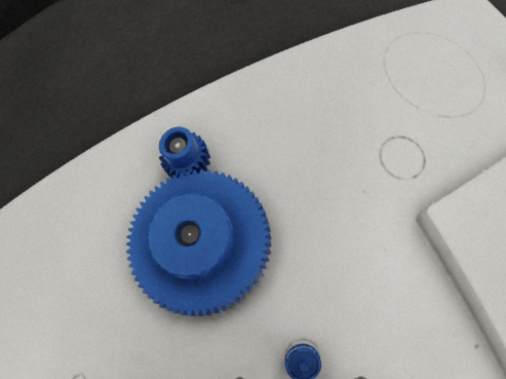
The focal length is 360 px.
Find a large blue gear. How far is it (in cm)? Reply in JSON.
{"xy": [220, 221], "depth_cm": 13.5}
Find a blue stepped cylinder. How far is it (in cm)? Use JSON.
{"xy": [296, 365], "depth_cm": 12.6}
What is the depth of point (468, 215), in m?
0.143
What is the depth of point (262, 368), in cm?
13.8
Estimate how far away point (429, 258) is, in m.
0.152
